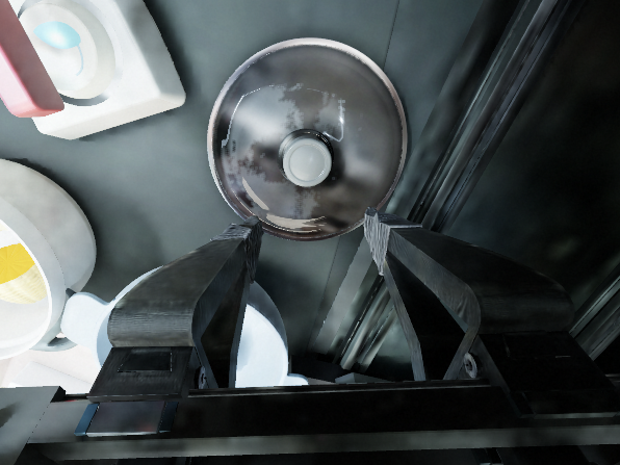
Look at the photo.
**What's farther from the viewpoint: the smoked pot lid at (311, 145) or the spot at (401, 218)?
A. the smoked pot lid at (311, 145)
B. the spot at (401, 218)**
A.

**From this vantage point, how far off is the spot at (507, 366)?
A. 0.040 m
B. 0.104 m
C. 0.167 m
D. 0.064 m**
D.

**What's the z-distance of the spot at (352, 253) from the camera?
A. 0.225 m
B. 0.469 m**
A.

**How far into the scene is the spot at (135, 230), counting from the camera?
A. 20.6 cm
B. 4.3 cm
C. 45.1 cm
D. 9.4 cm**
A.

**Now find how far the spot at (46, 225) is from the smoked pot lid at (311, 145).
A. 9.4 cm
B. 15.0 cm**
B.

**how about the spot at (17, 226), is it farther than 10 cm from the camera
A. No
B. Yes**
B.

